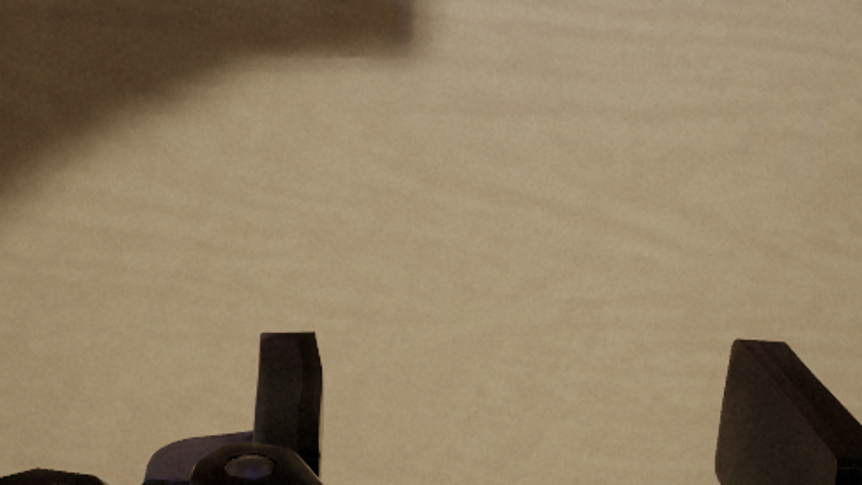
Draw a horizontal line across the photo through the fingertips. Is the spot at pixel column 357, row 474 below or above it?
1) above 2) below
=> 2)
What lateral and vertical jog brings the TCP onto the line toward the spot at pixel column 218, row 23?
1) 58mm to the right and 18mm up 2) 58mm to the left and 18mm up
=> 2)
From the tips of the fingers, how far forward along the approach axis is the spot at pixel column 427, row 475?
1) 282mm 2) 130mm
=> 1)
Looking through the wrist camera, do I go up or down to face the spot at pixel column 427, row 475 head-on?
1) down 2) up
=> 1)
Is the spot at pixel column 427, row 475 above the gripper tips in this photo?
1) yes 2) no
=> 2)
